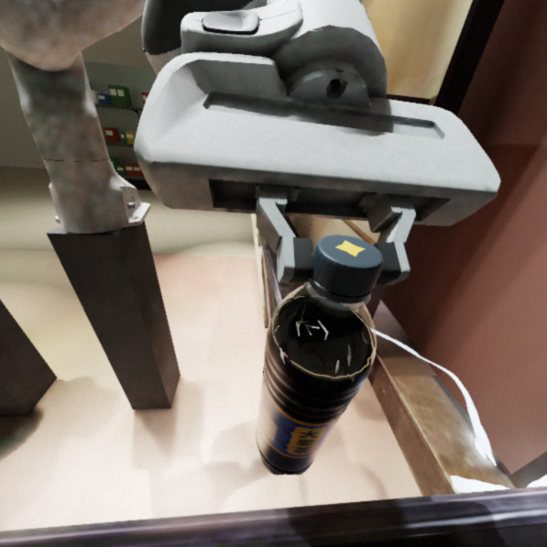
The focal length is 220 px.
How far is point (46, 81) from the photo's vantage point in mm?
392

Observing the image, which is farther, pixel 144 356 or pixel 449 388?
pixel 449 388

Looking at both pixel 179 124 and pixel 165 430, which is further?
pixel 165 430

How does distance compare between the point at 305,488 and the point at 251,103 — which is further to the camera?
the point at 305,488

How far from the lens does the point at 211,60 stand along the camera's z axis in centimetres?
11.4

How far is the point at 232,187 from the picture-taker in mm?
123

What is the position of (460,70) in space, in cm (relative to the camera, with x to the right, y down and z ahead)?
(44.7, -48.9, 53.0)

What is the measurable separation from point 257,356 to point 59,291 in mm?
1315

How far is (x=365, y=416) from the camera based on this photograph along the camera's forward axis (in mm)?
921

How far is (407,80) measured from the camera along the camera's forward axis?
0.674 metres

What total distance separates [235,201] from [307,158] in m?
0.047

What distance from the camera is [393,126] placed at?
0.135 meters

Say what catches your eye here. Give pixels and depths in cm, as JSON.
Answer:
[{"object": "blue label bottle", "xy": [305, 352], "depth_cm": 10.7}]

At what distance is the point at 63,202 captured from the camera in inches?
17.79

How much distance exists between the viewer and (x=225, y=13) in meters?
0.121

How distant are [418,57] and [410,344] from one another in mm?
1025

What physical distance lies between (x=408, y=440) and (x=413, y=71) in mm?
1183

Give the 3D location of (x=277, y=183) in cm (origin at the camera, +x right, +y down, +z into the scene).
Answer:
(0.2, -4.5, 11.1)
